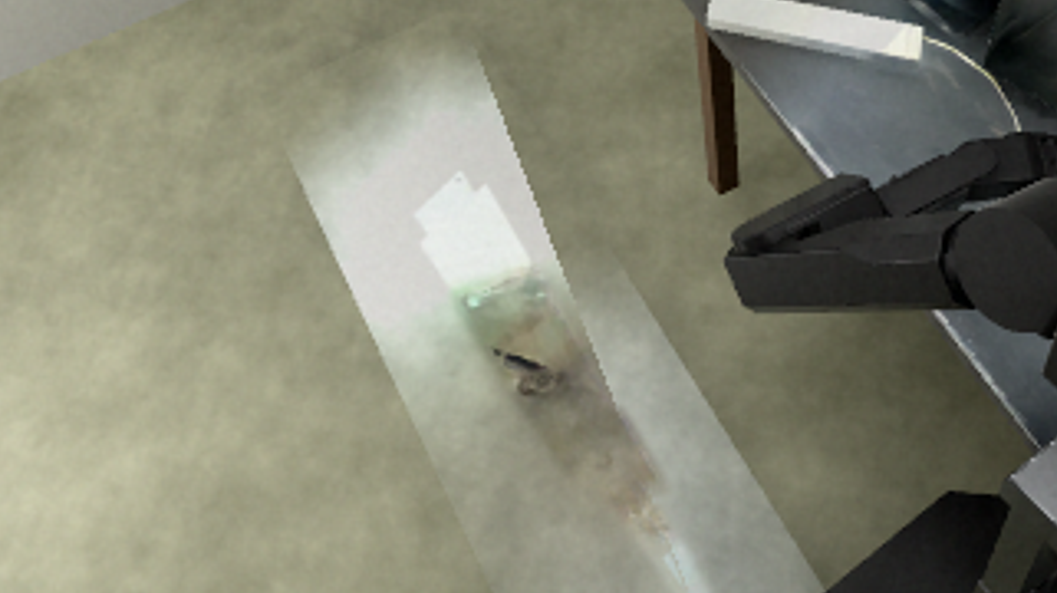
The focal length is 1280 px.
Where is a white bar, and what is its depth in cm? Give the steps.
Pixel: (824, 21)
Endpoints: (708, 6), (921, 49)
Apparent span = sqrt((921 - 708)^2 + (49 - 6)^2) = 217 px
True span: about 33.1 cm
Distance = focal length * true span / apparent span = 1280 * 33.1 / 217 = 195.2 cm
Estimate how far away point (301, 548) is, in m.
2.40
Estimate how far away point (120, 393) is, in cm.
262.3
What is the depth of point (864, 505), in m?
2.33
